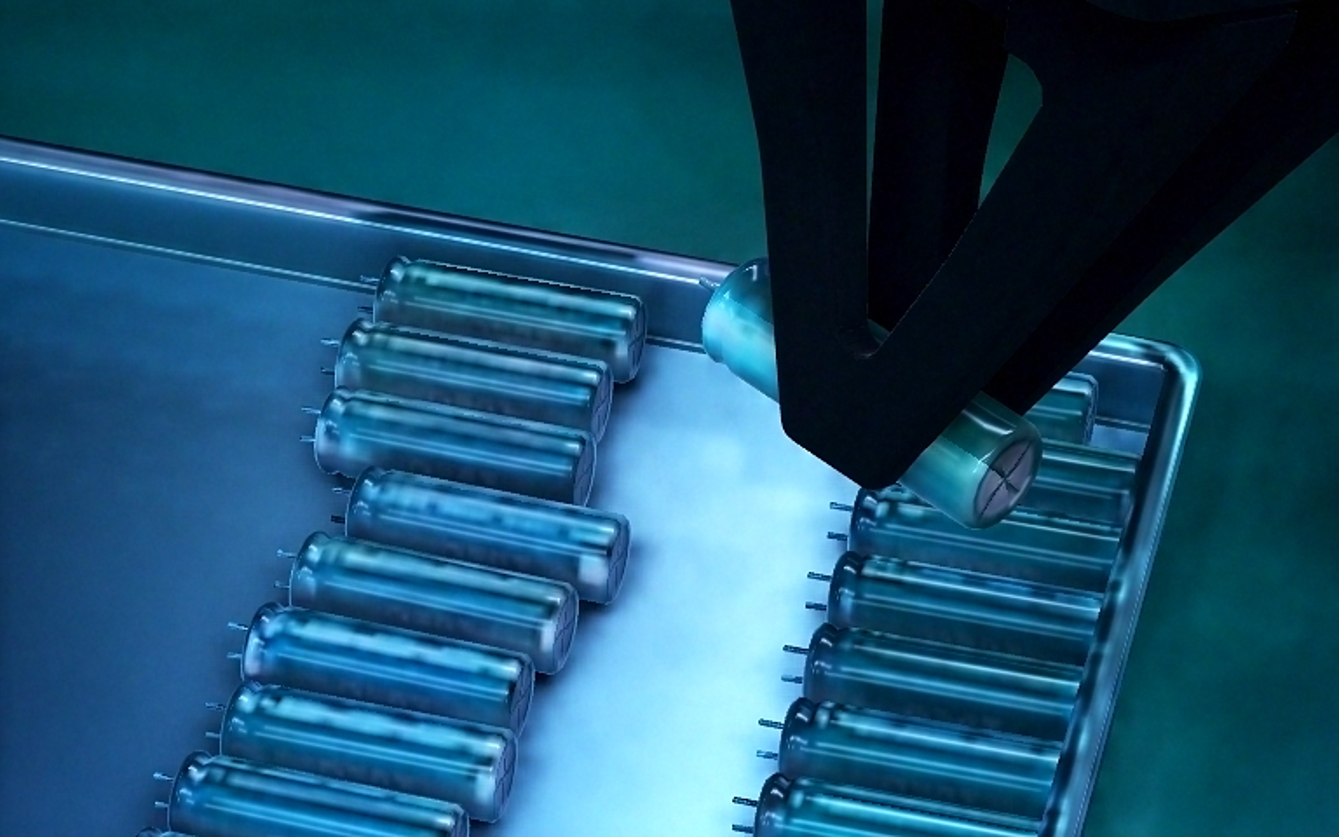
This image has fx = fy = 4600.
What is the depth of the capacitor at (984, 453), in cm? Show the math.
Real size ≈ 1.4 cm
Edges: (944, 514), (1012, 411)
Size in the image = √((1012 - 944)² + (514 - 411)²) = 123 px
Distance from the camera = focal length × real size / size in the image = 4600 × 1.4 / 123 = 52.4 cm
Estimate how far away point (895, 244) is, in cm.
51.7
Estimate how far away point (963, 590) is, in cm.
66.0
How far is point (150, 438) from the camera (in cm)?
70.6
